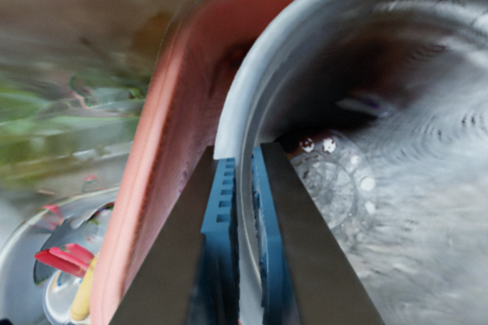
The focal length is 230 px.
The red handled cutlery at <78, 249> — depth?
0.256 m.
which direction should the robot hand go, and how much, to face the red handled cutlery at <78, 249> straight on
0.182 m to the left / 0.154 m down.
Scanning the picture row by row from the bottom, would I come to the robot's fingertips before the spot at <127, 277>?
No.
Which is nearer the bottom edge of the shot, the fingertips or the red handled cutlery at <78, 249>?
The red handled cutlery at <78, 249>.
